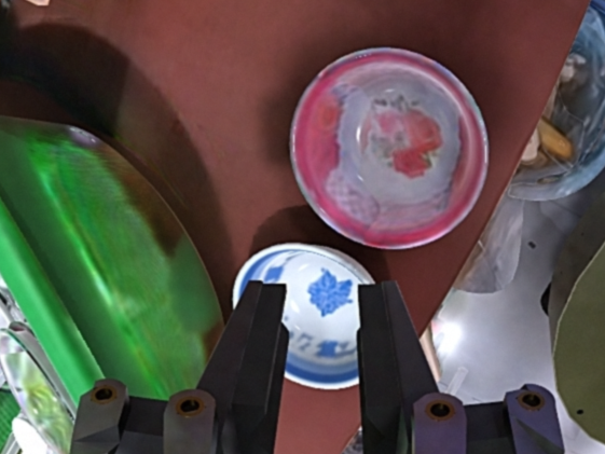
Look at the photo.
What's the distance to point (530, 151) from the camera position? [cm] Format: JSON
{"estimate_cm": 50}
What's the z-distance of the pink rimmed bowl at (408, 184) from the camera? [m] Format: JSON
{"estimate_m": 0.22}
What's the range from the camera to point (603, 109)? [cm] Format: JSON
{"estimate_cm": 50}
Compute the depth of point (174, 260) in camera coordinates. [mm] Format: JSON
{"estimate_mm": 248}
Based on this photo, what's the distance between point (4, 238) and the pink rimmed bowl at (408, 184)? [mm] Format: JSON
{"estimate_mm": 175}
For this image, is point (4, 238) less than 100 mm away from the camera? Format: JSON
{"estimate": false}
